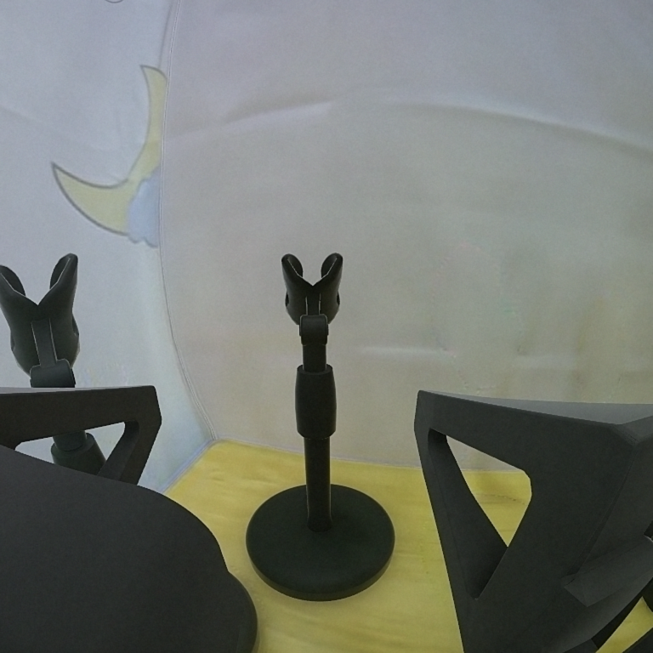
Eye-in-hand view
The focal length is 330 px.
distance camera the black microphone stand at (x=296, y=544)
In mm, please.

That's 188 millimeters.

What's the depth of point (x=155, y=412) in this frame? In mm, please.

Close to 97 millimeters.

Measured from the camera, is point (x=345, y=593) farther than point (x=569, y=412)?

Yes.

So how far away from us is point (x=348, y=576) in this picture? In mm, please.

About 163 millimeters.

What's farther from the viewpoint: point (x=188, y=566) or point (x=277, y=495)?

It's point (x=277, y=495).

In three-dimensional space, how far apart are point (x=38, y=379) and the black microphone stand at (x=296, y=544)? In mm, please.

My estimate is 184 millimeters.

